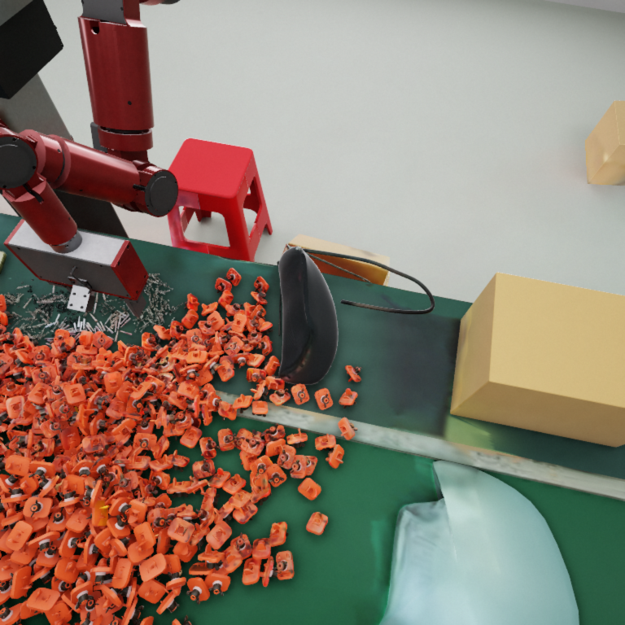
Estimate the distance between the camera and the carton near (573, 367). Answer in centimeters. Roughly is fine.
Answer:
62 centimetres from the camera.
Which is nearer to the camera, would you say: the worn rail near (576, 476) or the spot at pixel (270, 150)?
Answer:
The worn rail near (576, 476), by the look of it.
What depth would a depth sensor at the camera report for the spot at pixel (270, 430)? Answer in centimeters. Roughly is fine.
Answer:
It's 70 centimetres away.
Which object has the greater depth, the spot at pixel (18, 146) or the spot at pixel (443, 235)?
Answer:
The spot at pixel (443, 235) is deeper.
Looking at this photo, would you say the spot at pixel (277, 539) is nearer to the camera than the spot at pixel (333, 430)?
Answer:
yep
